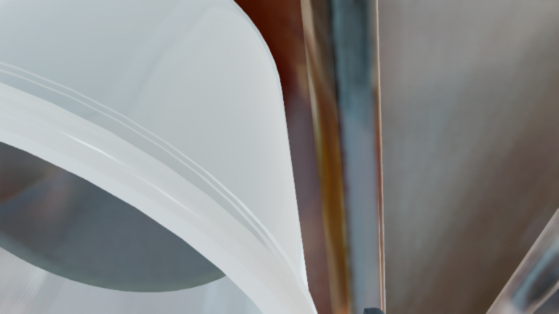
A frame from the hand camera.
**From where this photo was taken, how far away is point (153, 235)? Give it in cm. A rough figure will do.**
17 cm

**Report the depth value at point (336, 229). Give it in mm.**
176 mm

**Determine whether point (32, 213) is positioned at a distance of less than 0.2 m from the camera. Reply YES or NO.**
YES

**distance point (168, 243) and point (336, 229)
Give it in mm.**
51 mm

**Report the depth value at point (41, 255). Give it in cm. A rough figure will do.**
18 cm

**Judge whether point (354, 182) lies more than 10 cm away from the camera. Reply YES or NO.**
YES

